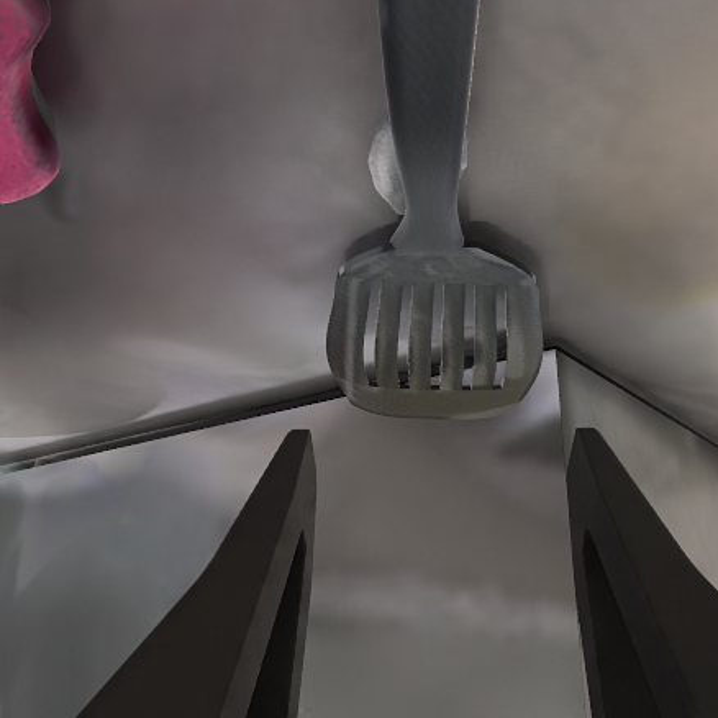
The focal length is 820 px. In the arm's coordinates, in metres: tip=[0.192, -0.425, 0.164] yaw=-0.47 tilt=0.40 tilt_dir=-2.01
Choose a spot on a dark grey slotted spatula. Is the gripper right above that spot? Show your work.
Dark grey slotted spatula: at (415, 7)
Spot straight below the gripper: (434, 72)
Gap right in the picture ≈ -0.004 m
Gap up in the picture ≈ 0.016 m
Picture right, in the arm's axes = (cos(yaw), sin(yaw)) = (cos(-0.47), sin(-0.47)) = (0.892, -0.453)
Picture up, in the arm's axes = (-sin(yaw), cos(yaw)) = (0.453, 0.892)
Move = gap right * picture right + gap up * picture up = -0.004 * (0.892, -0.453) + 0.016 * (0.453, 0.892) = (0.004, 0.016) m
Goal = tip + move = (0.192, -0.425) + (0.004, 0.016) = (0.196, -0.409) m
Distance to move = sqrt(0.004^2 + 0.016^2) = 0.016 m
Lined up (within 0.02 m)? 0.016 < 0.02, so yes
